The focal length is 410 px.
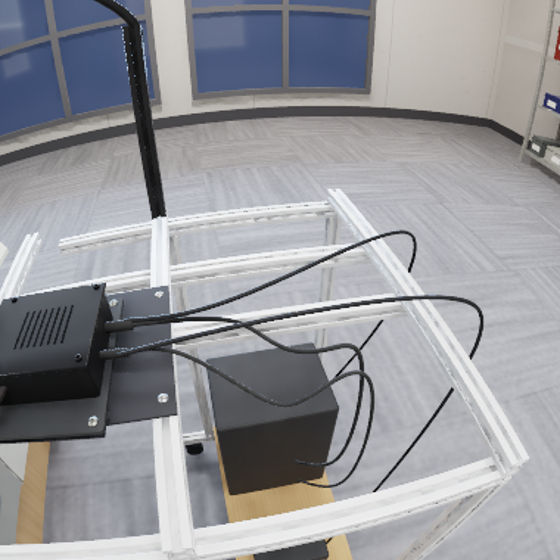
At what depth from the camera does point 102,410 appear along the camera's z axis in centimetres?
27.2

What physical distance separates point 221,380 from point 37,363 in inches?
17.59

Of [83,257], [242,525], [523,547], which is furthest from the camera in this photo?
[83,257]

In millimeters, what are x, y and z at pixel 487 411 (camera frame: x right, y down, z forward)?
(170, 99, 291)

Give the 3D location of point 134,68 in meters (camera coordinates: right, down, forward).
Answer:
(-0.161, -0.253, 0.418)

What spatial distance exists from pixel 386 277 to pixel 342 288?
1.02 m

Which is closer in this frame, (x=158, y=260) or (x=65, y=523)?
(x=158, y=260)

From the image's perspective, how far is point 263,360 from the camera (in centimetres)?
72.0

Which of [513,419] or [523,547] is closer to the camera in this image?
[523,547]

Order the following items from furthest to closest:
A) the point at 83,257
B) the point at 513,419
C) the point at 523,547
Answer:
the point at 83,257
the point at 513,419
the point at 523,547

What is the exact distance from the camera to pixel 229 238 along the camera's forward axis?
174.3 centimetres

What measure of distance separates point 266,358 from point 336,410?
162 mm

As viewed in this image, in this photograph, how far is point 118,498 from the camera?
813 millimetres

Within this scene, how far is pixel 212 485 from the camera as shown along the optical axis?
33.79 inches

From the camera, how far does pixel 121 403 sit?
289 mm

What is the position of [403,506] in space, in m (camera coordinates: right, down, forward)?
(0.090, 0.155, 0.248)

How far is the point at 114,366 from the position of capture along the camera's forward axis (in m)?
0.32

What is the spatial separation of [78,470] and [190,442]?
316mm

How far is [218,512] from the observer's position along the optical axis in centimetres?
80.4

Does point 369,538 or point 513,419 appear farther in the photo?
point 513,419

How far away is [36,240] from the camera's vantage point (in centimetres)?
51.4

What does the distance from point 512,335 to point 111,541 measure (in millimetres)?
1436

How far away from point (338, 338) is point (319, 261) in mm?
930
